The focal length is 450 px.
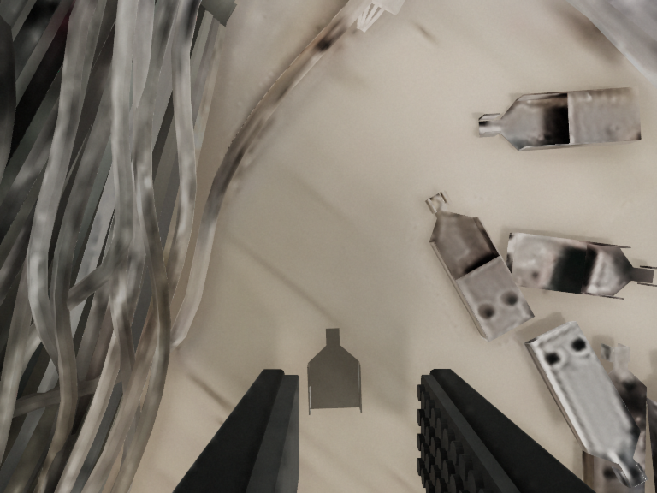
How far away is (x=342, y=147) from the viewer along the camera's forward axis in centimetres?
10.8

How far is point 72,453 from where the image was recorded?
0.336 feet

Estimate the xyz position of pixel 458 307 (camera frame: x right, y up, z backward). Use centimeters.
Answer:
(3.1, -1.5, -10.9)

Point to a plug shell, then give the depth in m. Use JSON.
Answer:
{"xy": [612, 125], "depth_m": 0.103}

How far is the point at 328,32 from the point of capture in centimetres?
10.0

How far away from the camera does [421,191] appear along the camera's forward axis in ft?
0.36

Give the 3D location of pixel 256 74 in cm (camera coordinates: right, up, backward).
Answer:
(-1.7, 4.1, -10.8)

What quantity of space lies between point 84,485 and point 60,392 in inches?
0.94

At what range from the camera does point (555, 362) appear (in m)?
0.10

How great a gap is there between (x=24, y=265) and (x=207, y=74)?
0.06m

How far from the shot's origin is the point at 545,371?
10.2 cm

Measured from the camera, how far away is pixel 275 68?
10.8cm

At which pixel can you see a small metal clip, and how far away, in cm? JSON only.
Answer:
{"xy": [334, 384], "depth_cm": 10.8}

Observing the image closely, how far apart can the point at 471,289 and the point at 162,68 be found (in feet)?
0.27

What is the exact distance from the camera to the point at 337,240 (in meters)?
0.11
